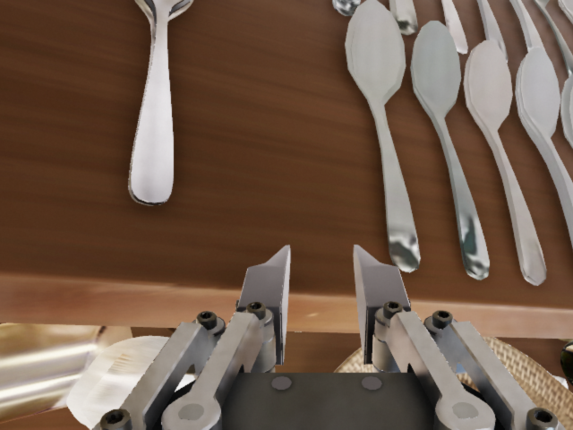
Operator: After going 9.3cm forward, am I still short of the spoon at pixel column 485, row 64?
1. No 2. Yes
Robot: 2
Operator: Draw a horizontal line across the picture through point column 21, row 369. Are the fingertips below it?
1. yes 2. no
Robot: 2
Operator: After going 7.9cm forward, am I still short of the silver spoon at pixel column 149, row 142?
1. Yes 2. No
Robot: 2
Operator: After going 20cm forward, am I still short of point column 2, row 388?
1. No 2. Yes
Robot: 1
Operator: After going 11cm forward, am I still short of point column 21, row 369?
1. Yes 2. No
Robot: 1
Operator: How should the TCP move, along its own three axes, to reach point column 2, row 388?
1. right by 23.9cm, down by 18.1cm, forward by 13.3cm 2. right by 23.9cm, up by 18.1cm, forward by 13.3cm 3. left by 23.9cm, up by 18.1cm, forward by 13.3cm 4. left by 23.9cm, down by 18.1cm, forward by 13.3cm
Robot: 4
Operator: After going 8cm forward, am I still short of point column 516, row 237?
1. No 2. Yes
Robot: 2
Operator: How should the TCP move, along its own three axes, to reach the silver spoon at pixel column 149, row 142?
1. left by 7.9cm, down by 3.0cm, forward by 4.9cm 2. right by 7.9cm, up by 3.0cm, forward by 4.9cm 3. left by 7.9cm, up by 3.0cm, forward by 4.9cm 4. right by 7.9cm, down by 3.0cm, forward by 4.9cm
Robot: 3
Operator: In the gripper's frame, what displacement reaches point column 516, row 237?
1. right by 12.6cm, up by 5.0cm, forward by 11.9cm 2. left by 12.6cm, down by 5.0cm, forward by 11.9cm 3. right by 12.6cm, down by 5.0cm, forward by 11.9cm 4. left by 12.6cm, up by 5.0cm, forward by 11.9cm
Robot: 3
